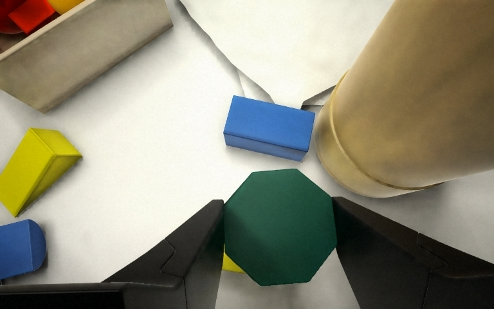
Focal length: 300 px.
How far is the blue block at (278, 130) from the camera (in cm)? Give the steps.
True size ≈ 5.9 cm
Endpoints: (227, 119), (310, 138)
Apparent size = √((310 - 227)² + (138 - 119)²) = 85 px
Depth = focal length × true size / apparent size = 300 × 5.9 / 85 = 20.8 cm
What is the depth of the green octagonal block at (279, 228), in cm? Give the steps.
True size ≈ 3.8 cm
Endpoints: (274, 169), (284, 284)
Apparent size = √((284 - 274)² + (284 - 169)²) = 115 px
Depth = focal length × true size / apparent size = 300 × 3.8 / 115 = 9.9 cm
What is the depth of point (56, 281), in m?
0.214
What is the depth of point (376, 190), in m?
0.202
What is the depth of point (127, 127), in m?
0.242
